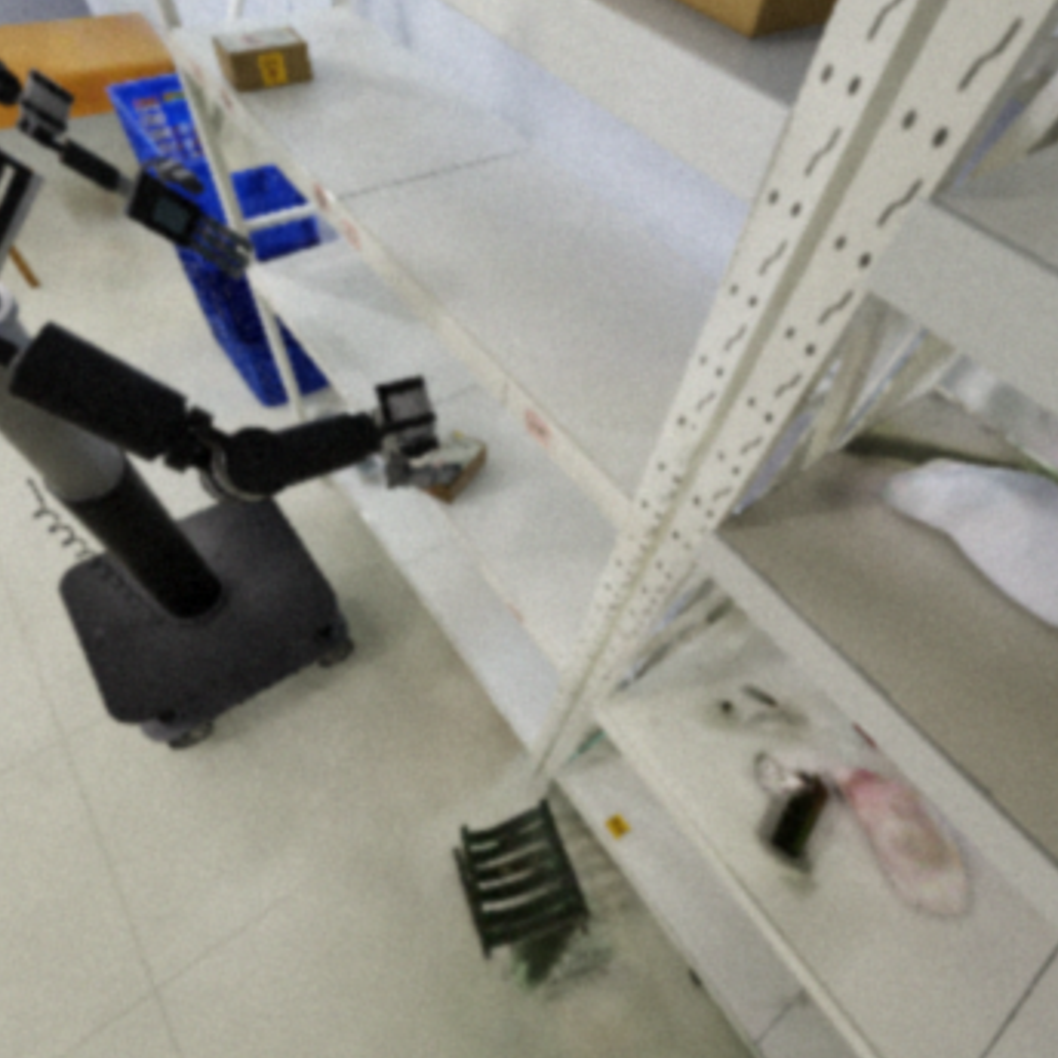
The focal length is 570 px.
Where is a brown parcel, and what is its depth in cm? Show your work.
Position in the image: (238, 63)
Edges: (219, 65), (307, 53)
Size in the image = sqrt((307 - 219)^2 + (65 - 53)^2) = 89 px
True size ≈ 15.6 cm
Depth = focal length * true size / size in the image = 570 * 15.6 / 89 = 99.9 cm
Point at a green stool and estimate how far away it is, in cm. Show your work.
Position in the image: (509, 835)
Edges: (467, 895), (571, 865)
Size in the image = sqrt((571 - 467)^2 + (895 - 865)^2) = 108 px
True size ≈ 27.3 cm
Depth = focal length * true size / size in the image = 570 * 27.3 / 108 = 144.1 cm
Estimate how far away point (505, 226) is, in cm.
89.1
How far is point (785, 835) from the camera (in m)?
0.92
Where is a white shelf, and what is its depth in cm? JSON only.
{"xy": [705, 96], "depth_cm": 35.4}
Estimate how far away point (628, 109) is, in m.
0.40
